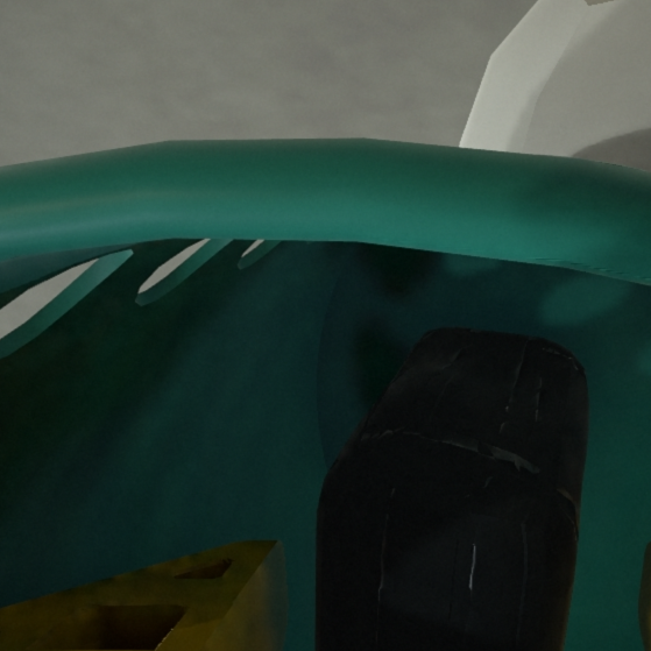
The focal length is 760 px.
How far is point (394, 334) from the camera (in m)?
0.144
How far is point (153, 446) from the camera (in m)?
0.104
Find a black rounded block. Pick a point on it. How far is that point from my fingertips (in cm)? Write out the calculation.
Where the fingertips would meet: at (459, 573), depth ≈ 9.9 cm
Black rounded block: at (396, 622), depth ≈ 8.5 cm
Ahead = object depth - fingertip depth = 8.5 - 9.9 = -1.4 cm
Right of the fingertips ≈ -0.8 cm
Down from the fingertips ≈ 0.0 cm
Total distance = √(ahead² + right² + down²) = √((-1.4)² + (-0.8)² + 0.0²) = 1.6 cm
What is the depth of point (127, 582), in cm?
8.1
